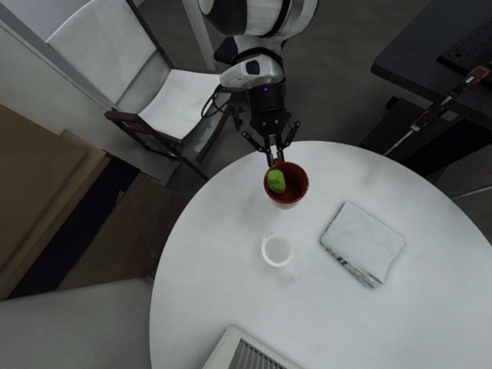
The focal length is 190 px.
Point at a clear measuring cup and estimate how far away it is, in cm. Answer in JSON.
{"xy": [284, 250], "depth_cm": 53.3}
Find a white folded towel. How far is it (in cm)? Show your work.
Pixel: (367, 243)
Endpoints: (346, 268), (378, 221)
Size in pixels = sqrt((378 - 346)^2 + (268 - 221)^2) = 57 px
Physical size: about 15.4 cm
Distance = focal length * physical size / size in pixels = 190 * 15.4 / 57 = 51.3 cm
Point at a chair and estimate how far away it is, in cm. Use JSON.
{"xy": [131, 35], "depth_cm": 89.4}
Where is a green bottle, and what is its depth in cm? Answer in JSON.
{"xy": [279, 182], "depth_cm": 35.6}
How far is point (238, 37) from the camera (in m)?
0.35
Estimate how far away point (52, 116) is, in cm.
73.7
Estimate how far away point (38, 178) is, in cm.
60.8
